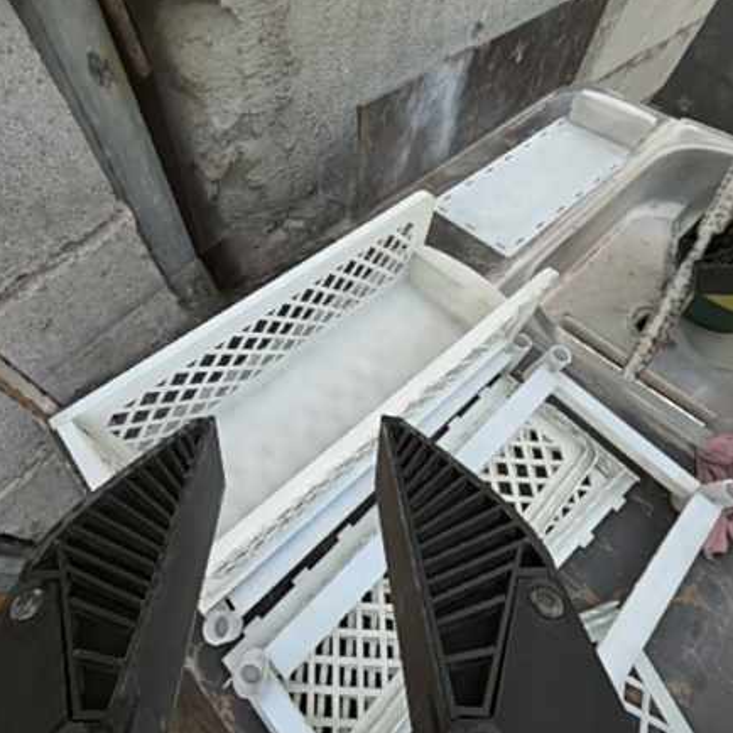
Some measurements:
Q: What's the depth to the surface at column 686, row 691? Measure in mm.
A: 352mm, roughly.
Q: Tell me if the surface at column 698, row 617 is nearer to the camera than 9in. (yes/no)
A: No
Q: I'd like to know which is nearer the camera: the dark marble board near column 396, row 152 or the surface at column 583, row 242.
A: Pretty sure it's the dark marble board near column 396, row 152.
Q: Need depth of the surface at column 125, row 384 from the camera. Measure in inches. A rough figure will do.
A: Depth: 10in.
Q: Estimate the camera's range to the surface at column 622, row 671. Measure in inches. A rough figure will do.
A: 12in from the camera.
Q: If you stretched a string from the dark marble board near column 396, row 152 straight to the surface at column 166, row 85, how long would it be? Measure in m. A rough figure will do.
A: I'd say 0.30m.
